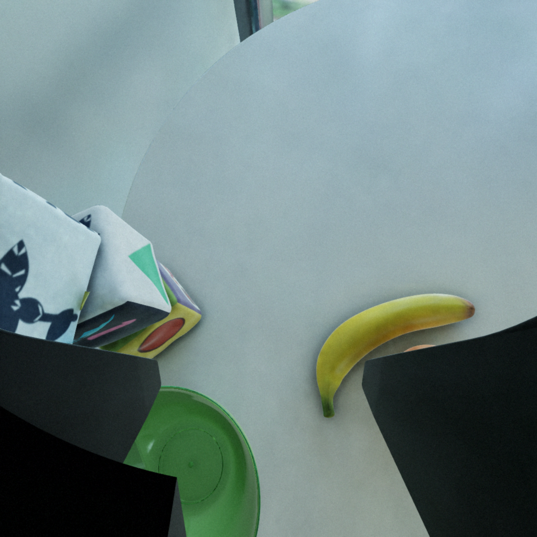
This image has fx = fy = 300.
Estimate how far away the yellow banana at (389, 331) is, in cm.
29.6
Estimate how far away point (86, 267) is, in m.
0.184
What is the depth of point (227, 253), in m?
0.367
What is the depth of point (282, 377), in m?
0.318
